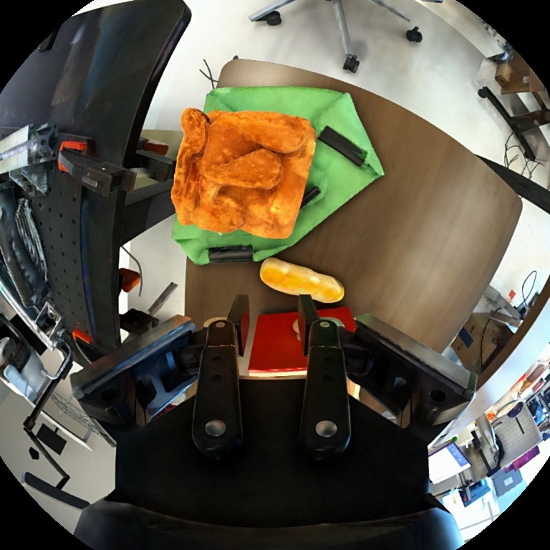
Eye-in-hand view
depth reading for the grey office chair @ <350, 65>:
56.7 cm
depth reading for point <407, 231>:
22.8 cm
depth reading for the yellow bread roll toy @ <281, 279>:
24.3 cm
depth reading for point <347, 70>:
61.4 cm
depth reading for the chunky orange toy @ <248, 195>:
17.9 cm
